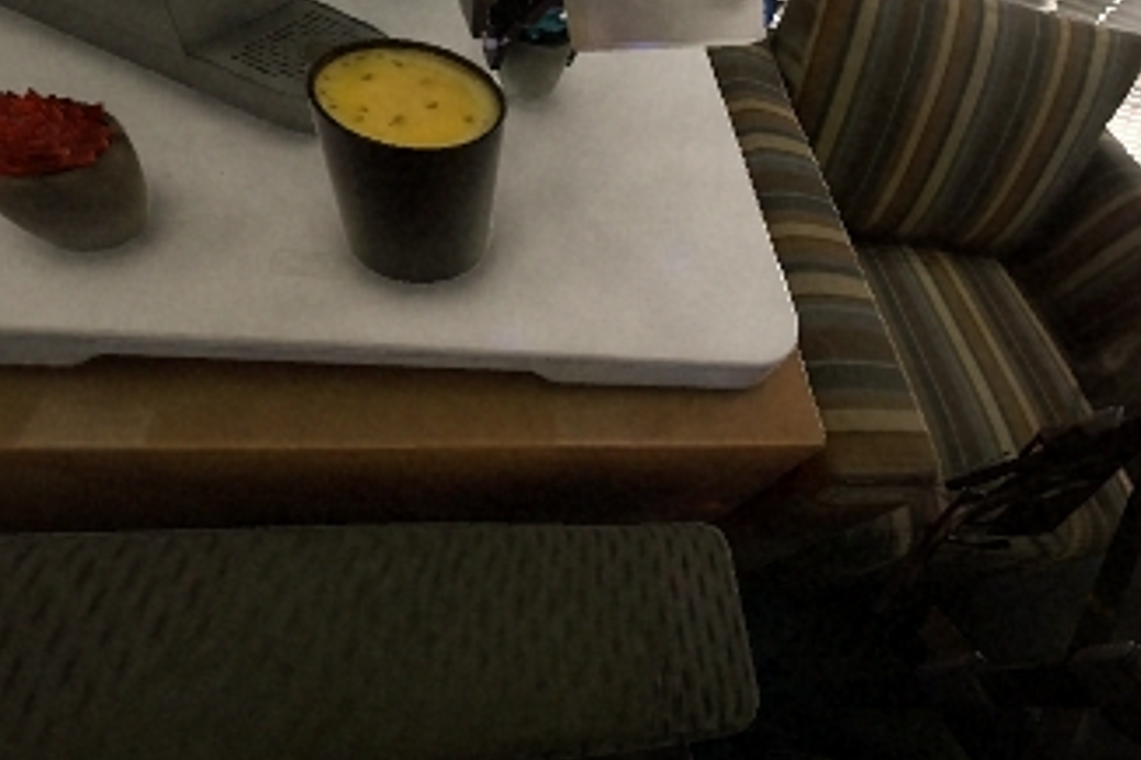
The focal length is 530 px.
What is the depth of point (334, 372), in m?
0.315
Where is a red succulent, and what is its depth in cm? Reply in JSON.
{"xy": [5, 152], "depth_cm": 22.4}
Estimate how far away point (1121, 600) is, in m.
0.274
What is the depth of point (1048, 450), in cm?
44.4
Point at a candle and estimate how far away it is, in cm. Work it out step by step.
Location: (446, 110)
Edge pixels: (406, 38), (406, 282)
Size in pixels = 282 - 38 = 244 px
Physical size: about 12.8 cm
Depth = focal length * physical size / size in pixels = 530 * 12.8 / 244 = 27.8 cm
